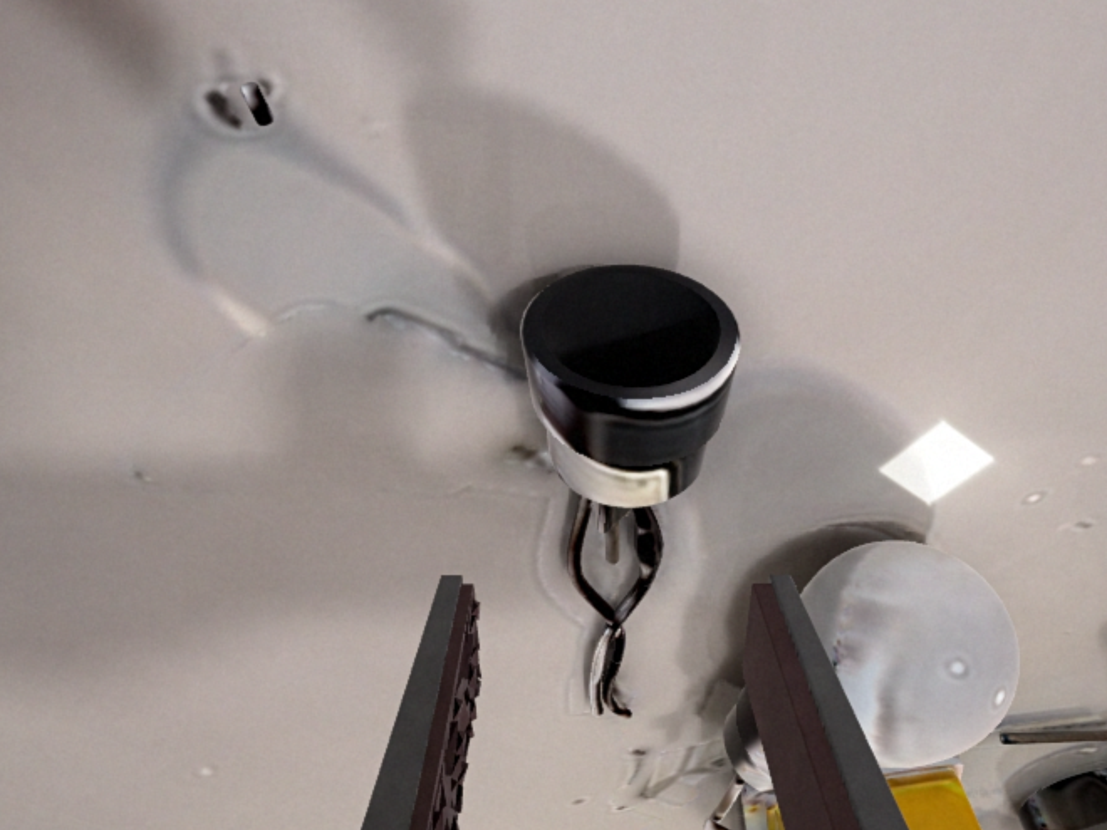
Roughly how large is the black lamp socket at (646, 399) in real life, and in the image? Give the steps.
Physical size ≈ 5.1 cm
Edge pixels: (604, 265), (677, 494)
Size in pixels = √((677 − 604)² + (494 − 265)²) = 240 px
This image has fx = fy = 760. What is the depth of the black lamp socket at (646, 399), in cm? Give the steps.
Depth = focal length × physical size ÷ size in pixels = 760 × 5.1 ÷ 240 = 16.1 cm
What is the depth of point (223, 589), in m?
0.230
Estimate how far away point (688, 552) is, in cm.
22.7
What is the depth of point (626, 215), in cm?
16.1
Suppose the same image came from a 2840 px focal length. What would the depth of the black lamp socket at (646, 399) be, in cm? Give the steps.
Depth = focal length × physical size ÷ size in pixels = 2840 × 5.1 ÷ 240 = 60.3 cm
